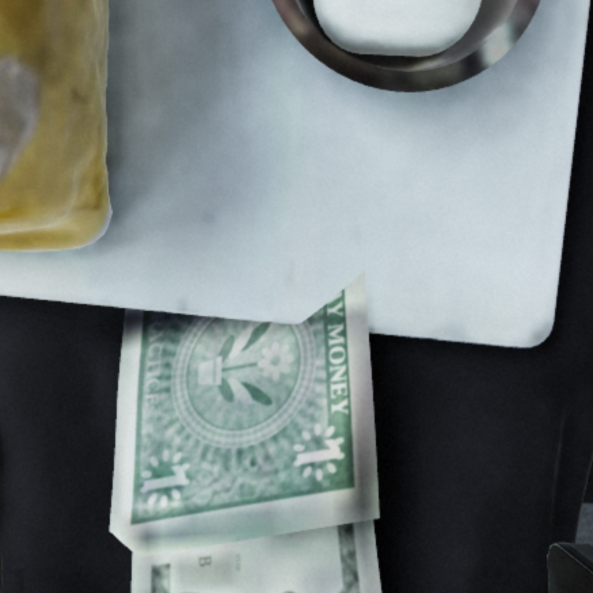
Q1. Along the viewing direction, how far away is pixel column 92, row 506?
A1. Roughly 16.4 centimeters.

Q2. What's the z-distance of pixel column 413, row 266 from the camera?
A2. Roughly 15.3 centimeters.

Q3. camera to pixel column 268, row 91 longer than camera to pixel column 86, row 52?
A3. Yes.

